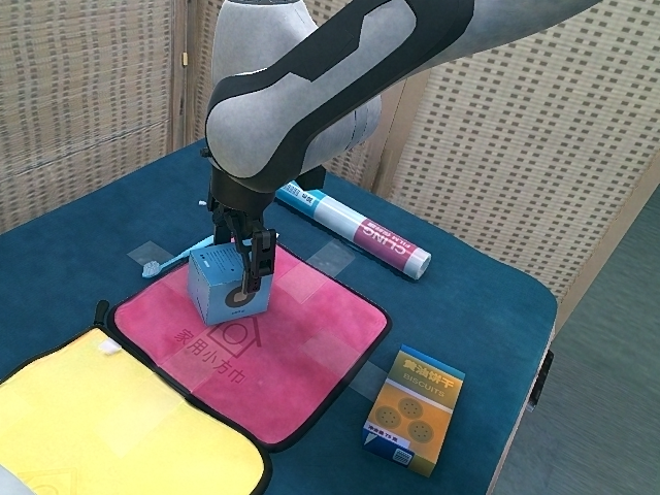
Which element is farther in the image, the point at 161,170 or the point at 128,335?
the point at 161,170

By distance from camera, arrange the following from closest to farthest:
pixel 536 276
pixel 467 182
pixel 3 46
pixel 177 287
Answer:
pixel 177 287
pixel 3 46
pixel 467 182
pixel 536 276

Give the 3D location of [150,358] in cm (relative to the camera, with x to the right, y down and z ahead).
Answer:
(-21.1, 13.0, 70.7)

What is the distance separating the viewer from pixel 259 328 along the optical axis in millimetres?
780

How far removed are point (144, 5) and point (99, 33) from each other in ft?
0.361

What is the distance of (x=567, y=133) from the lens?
3.486 feet

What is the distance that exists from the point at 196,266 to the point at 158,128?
706mm

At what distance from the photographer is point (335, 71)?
1.388 feet

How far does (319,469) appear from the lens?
64.5 centimetres

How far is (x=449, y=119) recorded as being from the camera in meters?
1.069

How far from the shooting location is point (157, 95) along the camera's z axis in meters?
1.303

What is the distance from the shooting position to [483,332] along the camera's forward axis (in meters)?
0.868

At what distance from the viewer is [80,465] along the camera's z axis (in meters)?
0.590

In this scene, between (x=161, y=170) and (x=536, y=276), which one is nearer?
(x=161, y=170)

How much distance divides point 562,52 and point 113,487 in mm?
898

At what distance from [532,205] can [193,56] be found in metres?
0.764

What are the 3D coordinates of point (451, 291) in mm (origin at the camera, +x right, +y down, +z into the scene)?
(187, 68, 927)

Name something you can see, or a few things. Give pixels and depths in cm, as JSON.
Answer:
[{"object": "pink towel", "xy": [245, 369], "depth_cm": 72.5}, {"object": "light blue toothbrush", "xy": [152, 271], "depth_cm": 81.1}]
